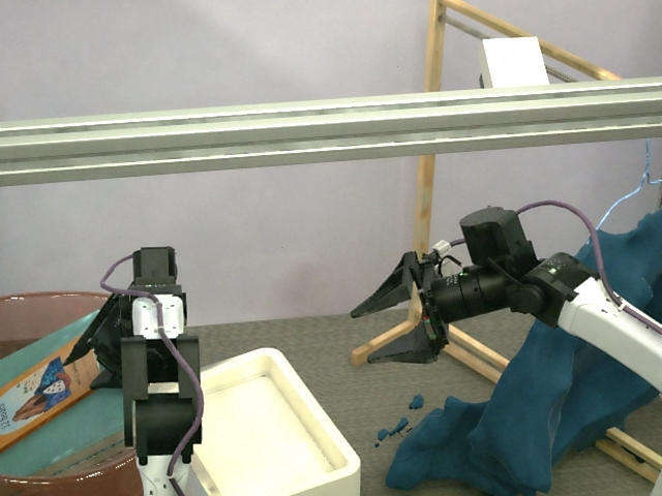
depth from camera for the wooden clothes rack at <437, 59>
I need it in m. Answer in a sentence.
The wooden clothes rack at <437, 59> is at a depth of 2.70 m.
What's the distance between the white box at <324, 429> and point <61, 383>, in m? Answer in a sentence.
Measured in 3D, the distance from the white box at <324, 429> to point <61, 383> is 0.50 m.
depth of the white box at <324, 429>
I need it in m. Answer in a sentence.
The white box at <324, 429> appears at a camera distance of 2.35 m.
Let me check the distance from the wooden clothes rack at <437, 59> to point <127, 433>. I need it in m. Answer in a sentence.
From the wooden clothes rack at <437, 59> to point <127, 433> it is 0.82 m.
please estimate depth for point <486, 24>
I need it in m. Answer in a sentence.
From the lens, point <486, 24> is about 2.59 m away.
Is point <424, 210> farther from the camera than point <192, 405>? Write 1 for yes and 0 for no.
1
Who's farther from the camera here, point <64, 390> or point <127, 433>? Answer in a sentence.
Of point <64, 390> and point <127, 433>, the one with the larger depth is point <64, 390>.
what is distance of point <612, 83> to the camera
I need it in m. Answer in a sentence.
The depth of point <612, 83> is 1.64 m.
